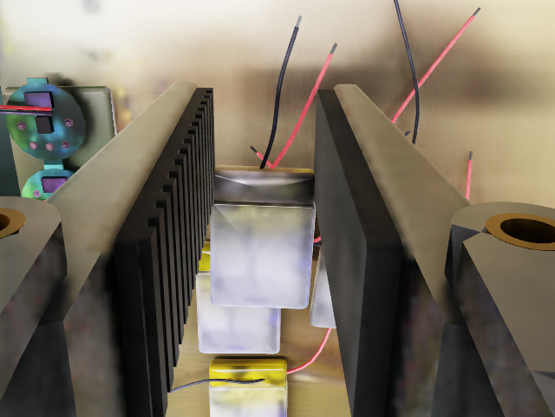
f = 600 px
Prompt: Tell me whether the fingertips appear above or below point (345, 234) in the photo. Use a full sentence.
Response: The fingertips appear above point (345, 234) in the photo.

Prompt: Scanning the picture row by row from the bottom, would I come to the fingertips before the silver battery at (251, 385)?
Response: No.

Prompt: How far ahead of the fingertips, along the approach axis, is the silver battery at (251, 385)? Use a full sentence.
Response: Looking down the gripper's axis, the fingertips are behind the silver battery at (251, 385) by 0.015 meters.

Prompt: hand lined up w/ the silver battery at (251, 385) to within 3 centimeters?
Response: no

